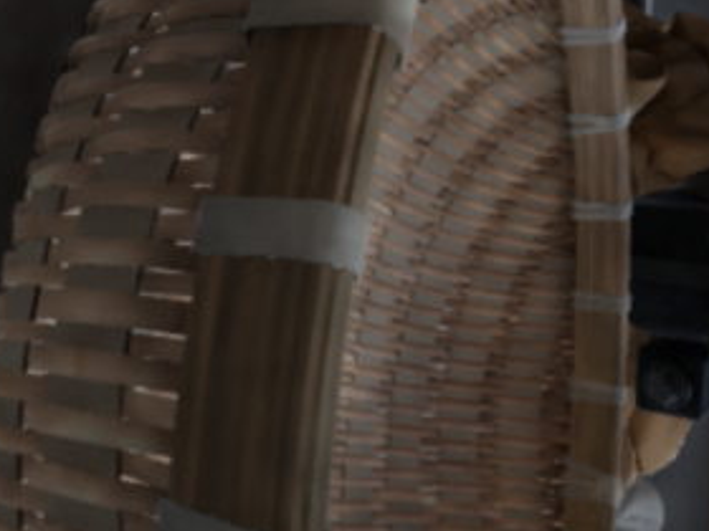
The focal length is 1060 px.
Determine whether point 168,236 or point 457,87 is closer to the camera.

Point 168,236

ok so point 1,527 and point 403,327, which one is further away from the camera in this shot

Point 403,327

If I'm looking through this camera, how far away is the woven basket near 272,44?

About 122 millimeters

What's the depth to point 24,89?

About 189 millimeters

What's the spatial distance between point 168,236 and the woven basket near 272,44?

About 25 millimeters

Identify whichever of point 206,509 and point 107,117 lies farther from the camera.

Point 107,117

